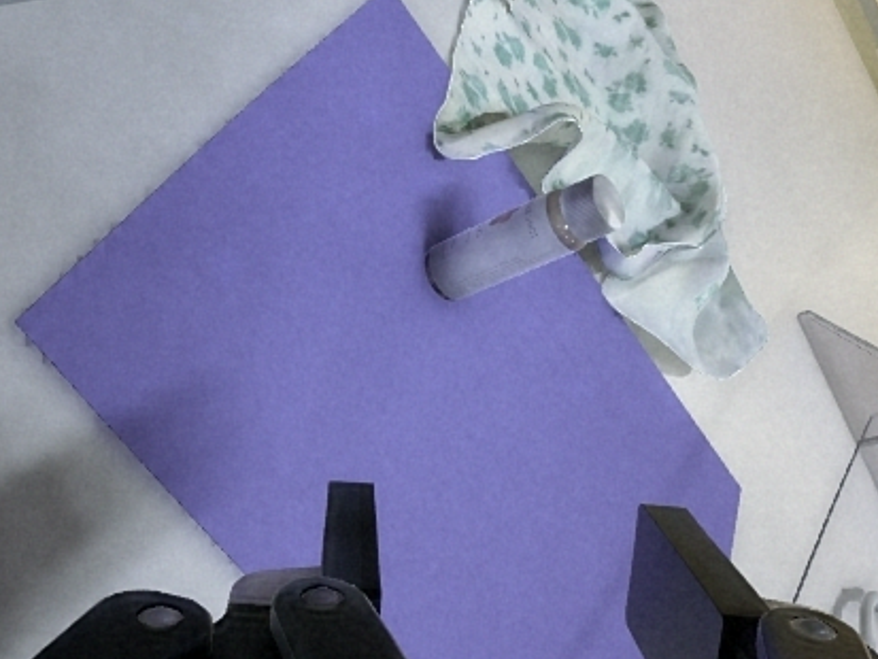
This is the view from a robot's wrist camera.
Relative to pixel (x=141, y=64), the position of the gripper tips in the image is lower.
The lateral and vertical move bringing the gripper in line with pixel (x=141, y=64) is 9 cm to the left and 8 cm up.
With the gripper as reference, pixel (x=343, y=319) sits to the left.
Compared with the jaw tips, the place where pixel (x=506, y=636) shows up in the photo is lower.
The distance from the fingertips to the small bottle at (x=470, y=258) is 22 cm.
